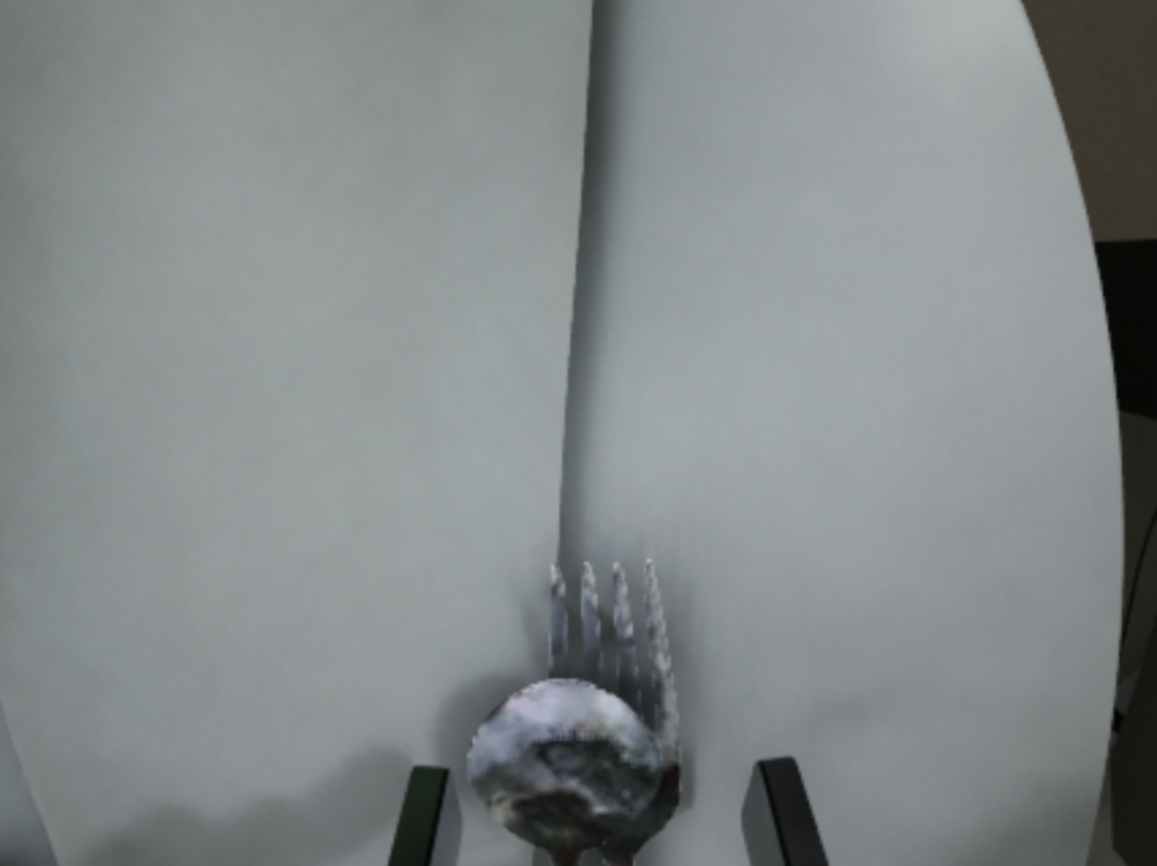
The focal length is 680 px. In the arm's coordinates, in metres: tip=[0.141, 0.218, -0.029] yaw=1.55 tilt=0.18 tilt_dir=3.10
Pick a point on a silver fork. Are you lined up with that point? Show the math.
Silver fork: pixel (664, 718)
Spot straight below the gripper: (603, 758)
Offset right in the picture ≈ 0.012 m
Offset up in the picture ≈ 0.007 m
Picture right, in the arm's axes = (cos(yaw), sin(yaw)) = (cos(1.55), sin(1.55)) = (0.021, 1.000)
Picture up, in the arm's axes = (-sin(yaw), cos(yaw)) = (-1.000, 0.021)
Move = offset right * picture right + offset up * picture up = 0.012 * (0.021, 1.000) + 0.007 * (-1.000, 0.021) = (-0.007, 0.012) m
New position = tip + move = (0.141, 0.218) + (-0.007, 0.012) = (0.134, 0.230) m
Length of the move = sqrt((-0.007)^2 + 0.012^2) = 0.014 m
Lined up (within 0.02 m)? 0.014 < 0.02, so yes
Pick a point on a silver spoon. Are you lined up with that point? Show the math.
Silver spoon: pixel (588, 761)
Spot straight below the gripper: (603, 758)
Offset right in the picture ≈ -0.003 m
Offset up in the picture ≈ -0.002 m
Picture right, in the arm's axes = (cos(yaw), sin(yaw)) = (cos(1.55), sin(1.55)) = (0.021, 1.000)
Picture up, in the arm's axes = (-sin(yaw), cos(yaw)) = (-1.000, 0.021)
Move = offset right * picture right + offset up * picture up = -0.003 * (0.021, 1.000) + (-0.002) * (-1.000, 0.021) = (0.002, -0.003) m
New position = tip + move = (0.141, 0.218) + (0.002, -0.003) = (0.143, 0.215) m
Length of the move = sqrt(0.002^2 + (-0.003)^2) = 0.004 m
Lined up (within 0.02 m)? 0.004 < 0.02, so yes
